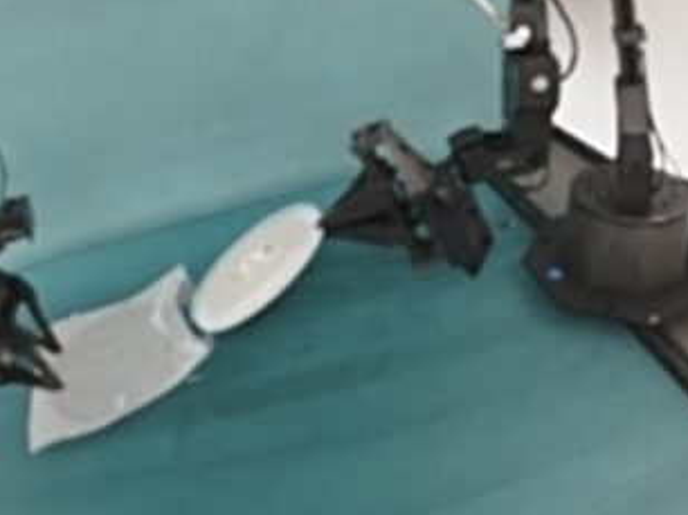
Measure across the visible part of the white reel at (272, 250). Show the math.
True size ≈ 17.3 cm
Endpoints: (198, 325), (314, 209)
Size in the image = √((314 − 198)² + (325 − 209)²) = 164 px
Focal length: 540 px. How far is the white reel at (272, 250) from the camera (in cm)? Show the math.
Depth = focal length × true size ÷ size in the image = 540 × 17.3 ÷ 164 = 57.0 cm
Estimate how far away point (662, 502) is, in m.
0.313
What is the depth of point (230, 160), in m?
0.772
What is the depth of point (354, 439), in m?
0.408
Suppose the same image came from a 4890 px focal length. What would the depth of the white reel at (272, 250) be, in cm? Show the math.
Depth = focal length × true size ÷ size in the image = 4890 × 17.3 ÷ 164 = 515.8 cm
